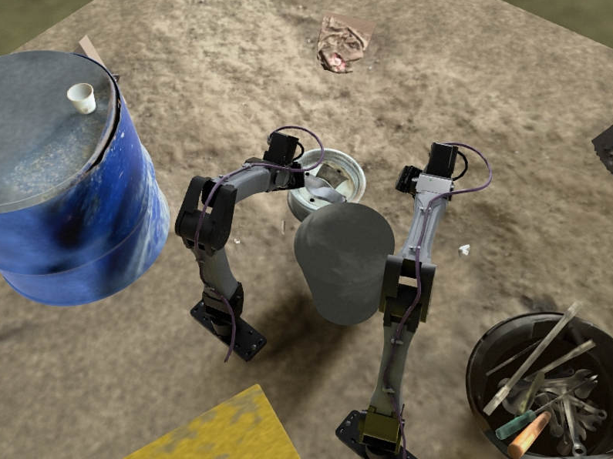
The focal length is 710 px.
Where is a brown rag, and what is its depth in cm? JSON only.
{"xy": [334, 45], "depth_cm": 226.6}
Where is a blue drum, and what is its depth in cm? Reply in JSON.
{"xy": [73, 265], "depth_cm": 158.1}
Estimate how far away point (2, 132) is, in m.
1.46
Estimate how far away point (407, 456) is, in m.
1.48
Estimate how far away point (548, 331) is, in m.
1.54
